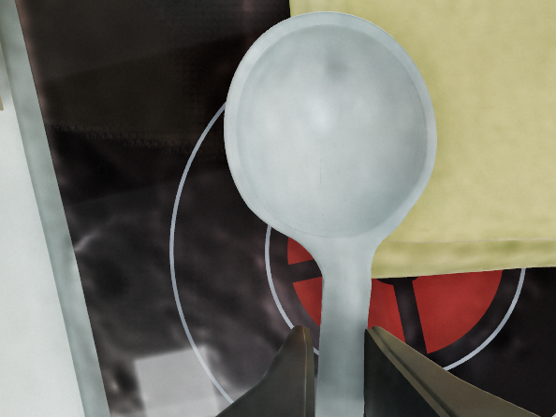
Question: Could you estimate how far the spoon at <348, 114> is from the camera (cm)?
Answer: ~11.8 centimetres

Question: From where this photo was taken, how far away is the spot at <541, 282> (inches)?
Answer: ~5.8 inches

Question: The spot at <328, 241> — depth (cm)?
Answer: ~11.2 centimetres

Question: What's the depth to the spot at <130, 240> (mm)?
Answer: ~155 millimetres

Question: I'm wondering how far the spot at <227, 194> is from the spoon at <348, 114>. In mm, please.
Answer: ~45 millimetres

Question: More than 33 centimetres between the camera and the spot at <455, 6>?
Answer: no

